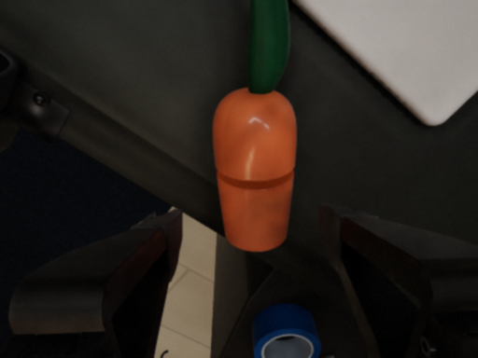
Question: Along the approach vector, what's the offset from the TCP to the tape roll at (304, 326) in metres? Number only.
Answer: 0.205

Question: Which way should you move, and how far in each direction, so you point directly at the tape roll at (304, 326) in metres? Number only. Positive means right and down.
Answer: +0.098, +0.331

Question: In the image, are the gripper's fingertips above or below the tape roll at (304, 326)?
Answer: above

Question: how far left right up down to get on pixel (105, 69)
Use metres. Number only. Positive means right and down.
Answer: -0.068, -0.056

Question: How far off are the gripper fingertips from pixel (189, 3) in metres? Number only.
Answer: 0.097

